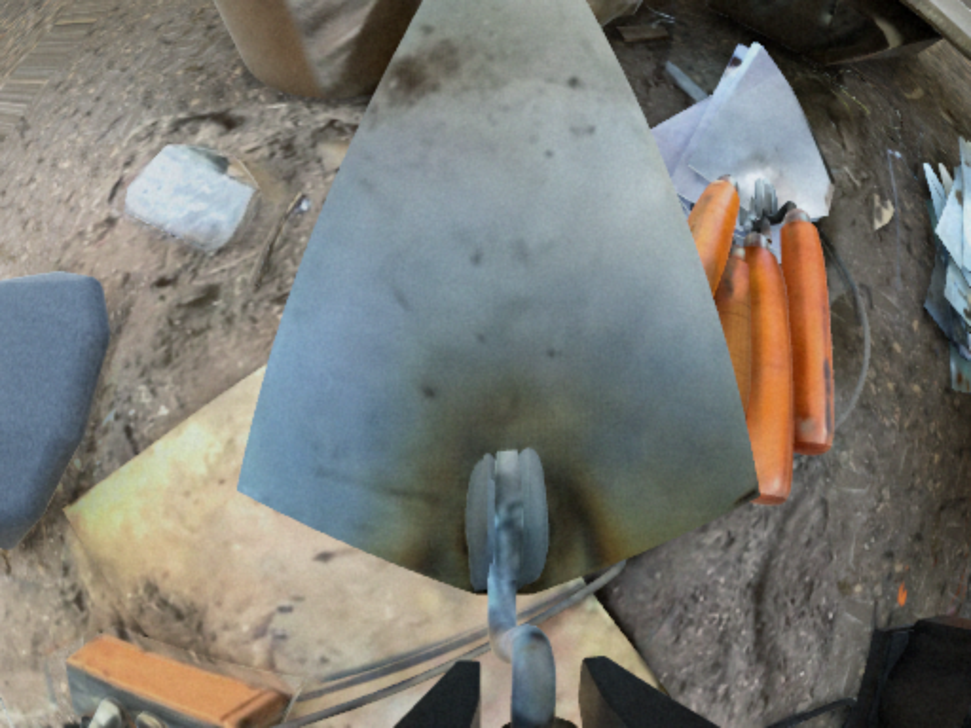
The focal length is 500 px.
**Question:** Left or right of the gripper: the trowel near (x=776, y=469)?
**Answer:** From what I can see, right.

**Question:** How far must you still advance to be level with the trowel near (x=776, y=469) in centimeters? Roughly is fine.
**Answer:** 13cm along the approach axis.

